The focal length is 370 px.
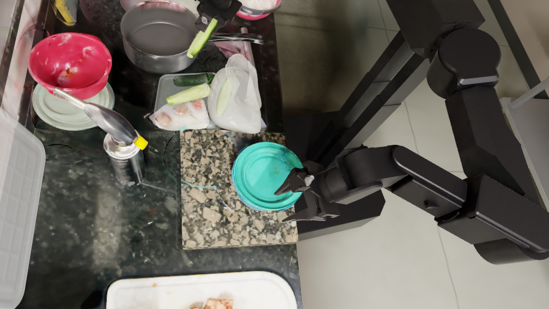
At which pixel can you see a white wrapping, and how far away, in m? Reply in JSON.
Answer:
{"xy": [183, 120], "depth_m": 1.004}

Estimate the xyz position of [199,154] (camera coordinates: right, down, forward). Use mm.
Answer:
(-198, -1, 968)

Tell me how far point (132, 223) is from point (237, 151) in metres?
0.32

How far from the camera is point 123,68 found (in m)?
1.05

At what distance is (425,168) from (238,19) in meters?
0.87

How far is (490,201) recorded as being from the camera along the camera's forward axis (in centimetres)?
60.7

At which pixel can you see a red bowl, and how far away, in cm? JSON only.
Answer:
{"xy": [87, 73], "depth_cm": 94.9}

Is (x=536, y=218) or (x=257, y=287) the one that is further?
(x=257, y=287)

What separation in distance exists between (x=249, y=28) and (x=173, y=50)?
274 millimetres

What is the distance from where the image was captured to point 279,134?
1054 mm

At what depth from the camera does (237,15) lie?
124.4 cm

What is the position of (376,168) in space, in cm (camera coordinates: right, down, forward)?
(16.8, 2.2, 60.3)

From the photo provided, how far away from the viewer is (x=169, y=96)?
40.36 inches

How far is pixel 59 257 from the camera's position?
0.81 m

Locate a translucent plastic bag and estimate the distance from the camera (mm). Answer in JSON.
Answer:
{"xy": [235, 108], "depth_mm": 980}

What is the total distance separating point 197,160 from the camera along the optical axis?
0.96 metres

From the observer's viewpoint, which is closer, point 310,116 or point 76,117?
point 76,117

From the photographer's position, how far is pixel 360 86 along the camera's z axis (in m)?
1.31

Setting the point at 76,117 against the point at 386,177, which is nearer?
the point at 386,177

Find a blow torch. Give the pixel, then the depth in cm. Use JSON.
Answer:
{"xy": [123, 160], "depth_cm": 76.7}

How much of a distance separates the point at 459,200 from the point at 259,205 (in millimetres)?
410
